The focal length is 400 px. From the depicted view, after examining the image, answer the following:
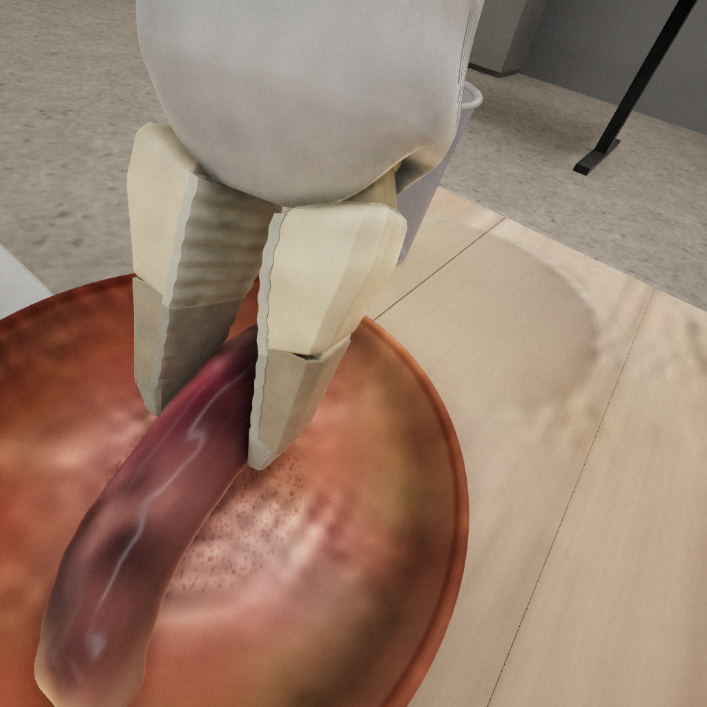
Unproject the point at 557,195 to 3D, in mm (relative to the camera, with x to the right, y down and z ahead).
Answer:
(867, -673, 1685)

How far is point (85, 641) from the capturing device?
0.10 meters

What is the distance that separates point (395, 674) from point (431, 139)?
0.15 m

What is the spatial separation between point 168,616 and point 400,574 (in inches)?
3.40

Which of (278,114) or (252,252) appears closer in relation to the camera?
(278,114)

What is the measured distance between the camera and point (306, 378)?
12.4cm

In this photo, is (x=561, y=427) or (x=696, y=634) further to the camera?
(x=561, y=427)

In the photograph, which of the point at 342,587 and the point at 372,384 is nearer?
the point at 342,587

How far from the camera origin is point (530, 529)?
0.20 m

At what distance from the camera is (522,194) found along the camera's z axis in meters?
1.63

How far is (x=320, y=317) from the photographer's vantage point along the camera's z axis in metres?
0.11

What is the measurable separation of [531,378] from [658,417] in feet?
0.28

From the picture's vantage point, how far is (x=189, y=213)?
0.12m

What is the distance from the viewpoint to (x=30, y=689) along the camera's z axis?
12.0 centimetres

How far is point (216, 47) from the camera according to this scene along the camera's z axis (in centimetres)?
9.1

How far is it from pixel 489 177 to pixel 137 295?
6.083ft

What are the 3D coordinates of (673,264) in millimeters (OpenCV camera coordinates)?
(1144, -320, 1418)
